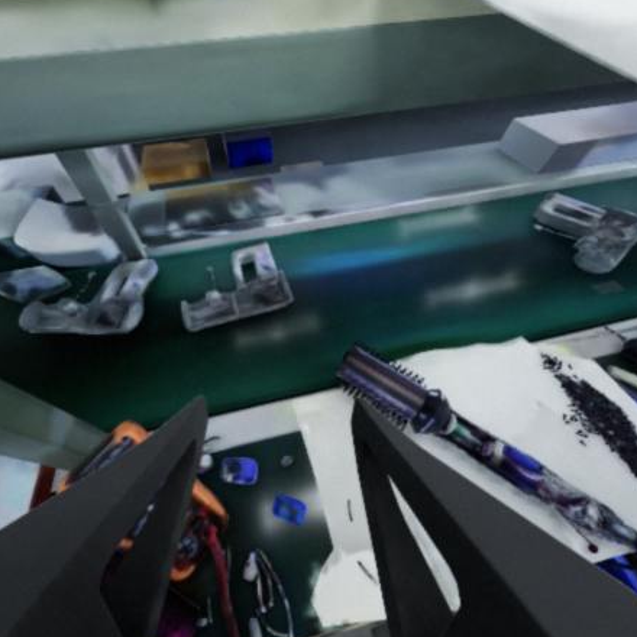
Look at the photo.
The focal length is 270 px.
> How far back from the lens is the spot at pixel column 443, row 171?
I'd say 36.3 inches.
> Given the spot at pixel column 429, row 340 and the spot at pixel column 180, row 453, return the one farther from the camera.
The farther one is the spot at pixel column 429, row 340.
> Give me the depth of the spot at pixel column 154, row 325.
Estimated at 20.9 inches.
